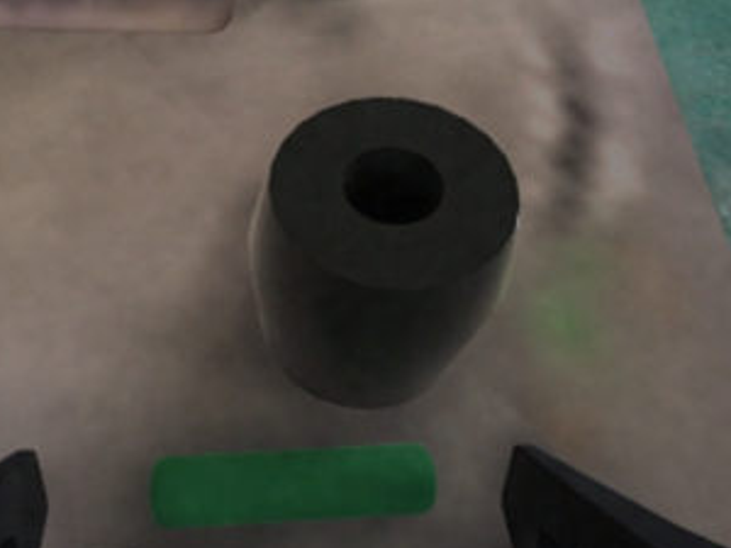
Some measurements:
please estimate depth for the chuck seen at column 422, row 213
Use centimeters. Answer in JSON.
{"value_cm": 13.0}
please estimate depth for the spot at column 166, row 481
Use centimeters. Answer in JSON.
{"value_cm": 11.3}
please estimate depth for the green cylinder seen at column 347, row 488
Use centimeters. Answer in JSON.
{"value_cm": 11.9}
please estimate depth for the spot at column 542, row 539
Use centimeters. Answer in JSON.
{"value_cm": 10.5}
please estimate depth for the spot at column 434, row 339
Use centimeters. Answer in JSON.
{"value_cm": 11.6}
